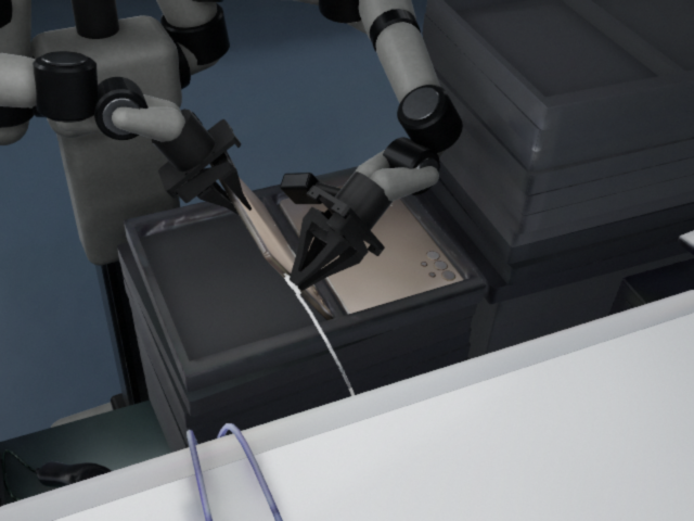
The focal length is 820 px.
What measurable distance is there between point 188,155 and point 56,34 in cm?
38.7

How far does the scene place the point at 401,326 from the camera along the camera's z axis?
42.38 inches

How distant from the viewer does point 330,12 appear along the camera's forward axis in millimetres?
1130

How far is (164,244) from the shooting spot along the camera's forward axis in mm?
1157

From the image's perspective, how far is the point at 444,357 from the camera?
1.169 metres

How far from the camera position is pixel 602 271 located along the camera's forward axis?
1.164 metres

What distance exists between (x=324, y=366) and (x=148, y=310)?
0.243m

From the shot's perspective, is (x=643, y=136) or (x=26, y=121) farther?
(x=26, y=121)

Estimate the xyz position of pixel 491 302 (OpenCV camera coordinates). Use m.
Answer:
(0.196, 0.057, 1.112)

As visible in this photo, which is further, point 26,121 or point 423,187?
point 26,121

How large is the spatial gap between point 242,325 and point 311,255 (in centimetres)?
15.6

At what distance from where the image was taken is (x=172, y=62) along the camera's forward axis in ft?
3.915

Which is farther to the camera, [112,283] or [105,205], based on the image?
[112,283]

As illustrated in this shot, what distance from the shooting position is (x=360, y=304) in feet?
3.537

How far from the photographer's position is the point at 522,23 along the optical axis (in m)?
1.121

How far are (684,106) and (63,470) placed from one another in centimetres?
98.6

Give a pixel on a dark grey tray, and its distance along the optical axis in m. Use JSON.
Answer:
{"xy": [249, 381], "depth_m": 0.998}

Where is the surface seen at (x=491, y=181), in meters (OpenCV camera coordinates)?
(0.189, -0.102, 1.070)
